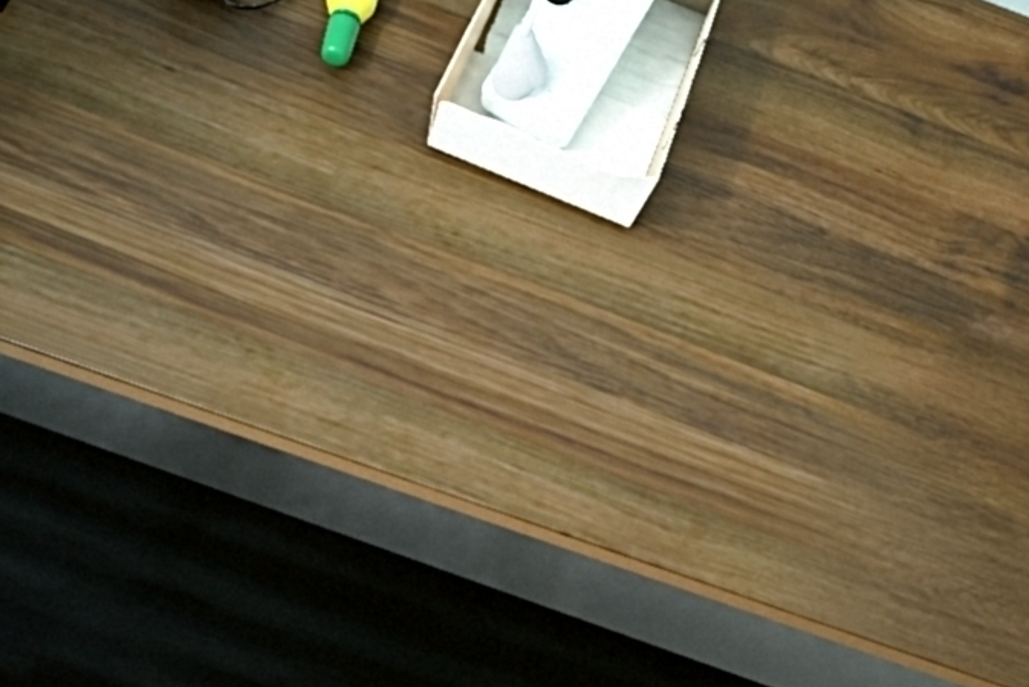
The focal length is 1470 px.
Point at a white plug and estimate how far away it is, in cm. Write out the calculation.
Pixel: (528, 60)
Endpoints: (505, 100), (538, 38)
Size in the image = √((538 − 505)² + (100 − 38)²) = 70 px
Real size ≈ 5.5 cm
Distance = focal length × real size / size in the image = 1470 × 5.5 / 70 = 115.5 cm
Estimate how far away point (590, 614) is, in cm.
175.8
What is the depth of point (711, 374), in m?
1.071
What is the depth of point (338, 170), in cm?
108.6
